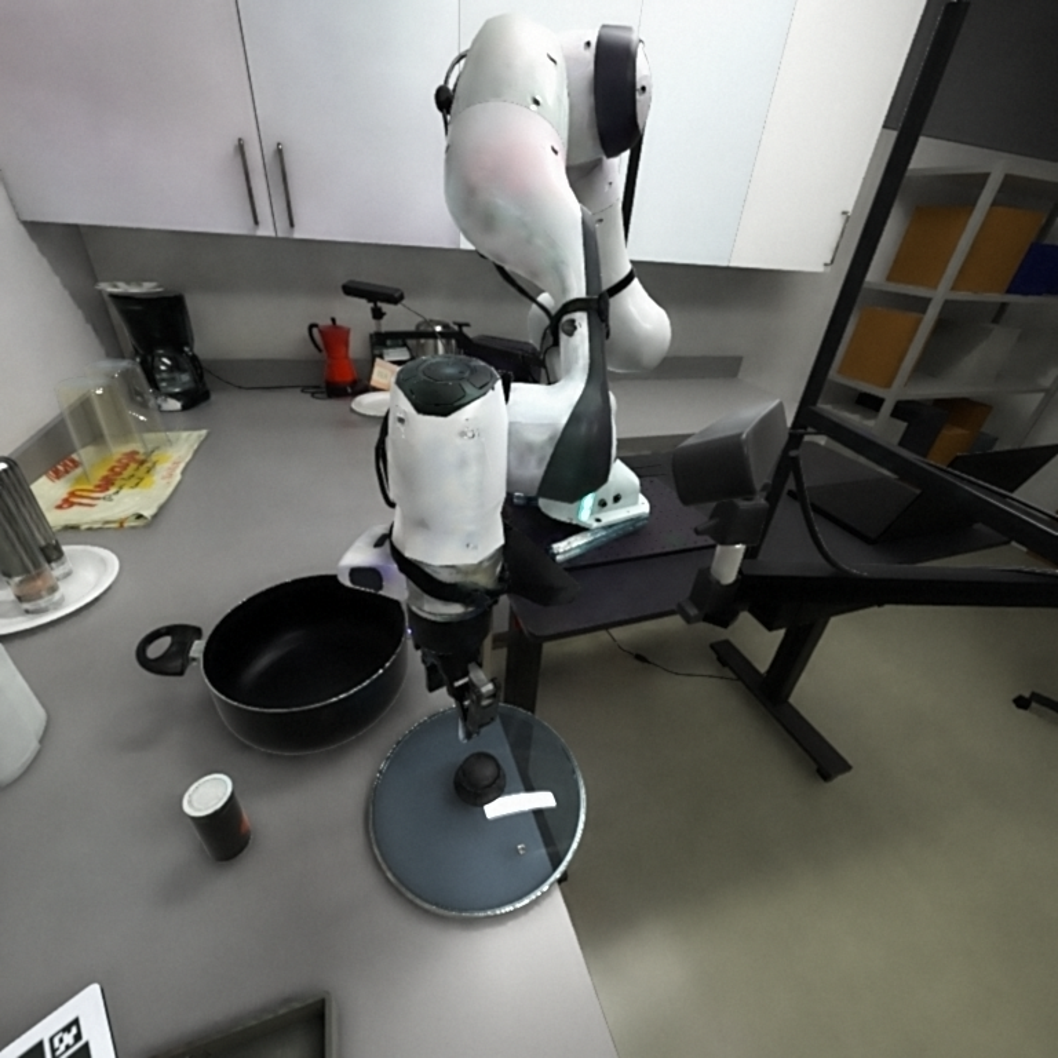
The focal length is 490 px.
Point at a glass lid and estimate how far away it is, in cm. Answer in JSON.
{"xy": [464, 796], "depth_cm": 54.2}
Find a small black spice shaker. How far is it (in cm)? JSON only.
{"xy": [232, 827], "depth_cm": 48.4}
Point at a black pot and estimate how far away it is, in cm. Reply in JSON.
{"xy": [316, 634], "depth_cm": 76.8}
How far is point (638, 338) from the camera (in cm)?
73.3
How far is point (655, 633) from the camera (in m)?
2.162
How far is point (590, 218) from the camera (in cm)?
42.2
